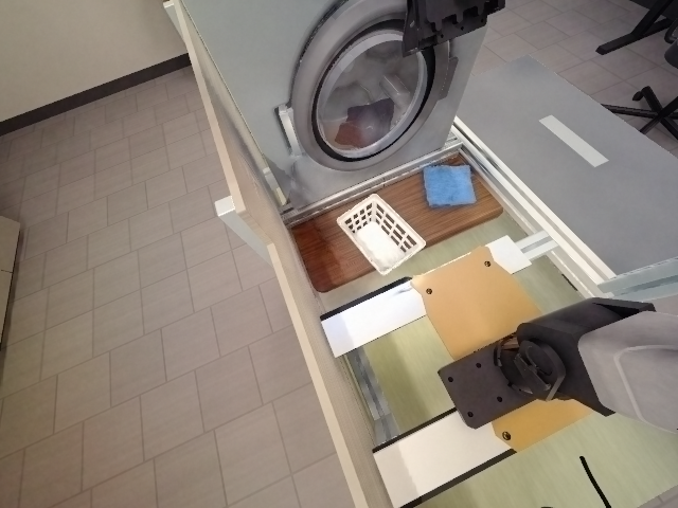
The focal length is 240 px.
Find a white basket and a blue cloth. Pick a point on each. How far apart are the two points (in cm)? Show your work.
White basket: at (374, 242), depth ~ 50.9 cm
Blue cloth: at (449, 178), depth ~ 54.5 cm
Gap across the image ~ 23.1 cm
Depth gap = 54.5 - 50.9 = 3.6 cm
Total distance = sqrt(gap across the image**2 + depth gap**2) = sqrt(23.1**2 + 3.6**2) = 23.4 cm
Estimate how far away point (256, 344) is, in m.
1.301
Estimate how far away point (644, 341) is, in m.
0.148
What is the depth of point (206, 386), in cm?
124.6
